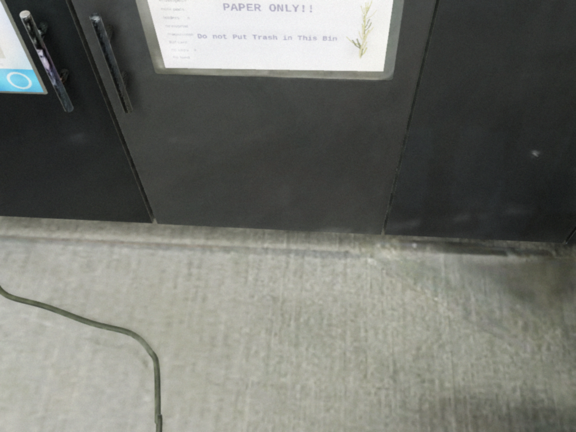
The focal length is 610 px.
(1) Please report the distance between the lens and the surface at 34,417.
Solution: About 40 inches
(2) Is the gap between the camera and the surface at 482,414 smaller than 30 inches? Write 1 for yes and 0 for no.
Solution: 0
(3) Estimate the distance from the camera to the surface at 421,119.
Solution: About 32 inches
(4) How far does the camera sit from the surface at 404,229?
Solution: About 42 inches
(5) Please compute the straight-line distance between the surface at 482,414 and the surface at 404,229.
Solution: About 13 inches
